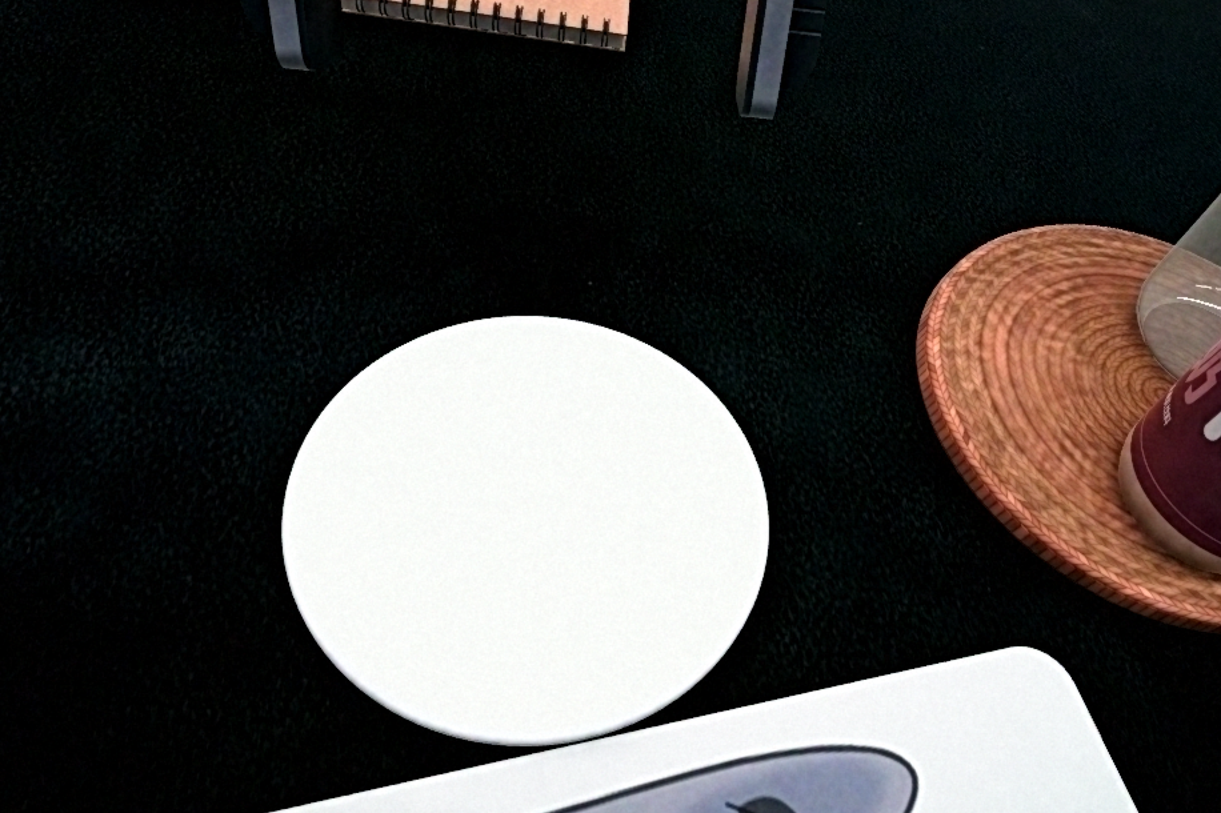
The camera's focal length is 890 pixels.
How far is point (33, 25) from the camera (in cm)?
31.3
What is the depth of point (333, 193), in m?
0.291
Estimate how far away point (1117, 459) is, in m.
0.270
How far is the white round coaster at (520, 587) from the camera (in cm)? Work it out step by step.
Real size ≈ 12.3 cm
Edge pixels: (281, 531), (768, 531)
Size in pixels = 768 - 281 = 487 px
Distance from the camera = focal length × real size / size in pixels = 890 × 12.3 / 487 = 22.5 cm
